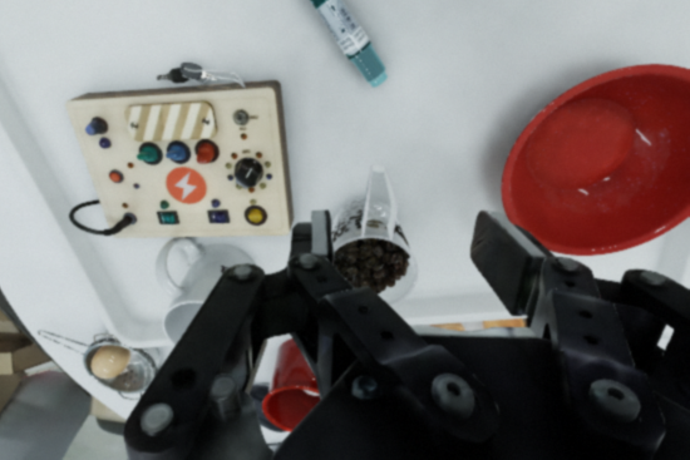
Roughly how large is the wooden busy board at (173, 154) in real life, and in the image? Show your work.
Actual span ≈ 20.0 cm
Edge pixels: (85, 162), (287, 144)
Span in the image = sqrt((287 - 85)^2 + (162 - 144)^2) = 203 px
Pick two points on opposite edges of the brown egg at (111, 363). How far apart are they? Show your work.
Actual span ≈ 4.5 cm
Edge pixels: (111, 344), (111, 378)
Span in the image = 378 - 344 = 34 px
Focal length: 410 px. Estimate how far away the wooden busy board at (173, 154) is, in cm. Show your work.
Distance = focal length * actual span / span in the image = 410 * 20.0 / 203 = 40.4 cm
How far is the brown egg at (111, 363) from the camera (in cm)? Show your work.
Distance = focal length * actual span / span in the image = 410 * 4.5 / 34 = 54.3 cm
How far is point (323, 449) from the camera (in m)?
0.069
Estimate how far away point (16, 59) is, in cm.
39.3
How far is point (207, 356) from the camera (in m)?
0.085
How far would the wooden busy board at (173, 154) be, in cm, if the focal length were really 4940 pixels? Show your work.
Distance = focal length * actual span / span in the image = 4940 * 20.0 / 203 = 486.7 cm
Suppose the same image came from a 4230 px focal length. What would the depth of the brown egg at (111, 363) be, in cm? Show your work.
Distance = focal length * actual span / span in the image = 4230 * 4.5 / 34 = 559.9 cm
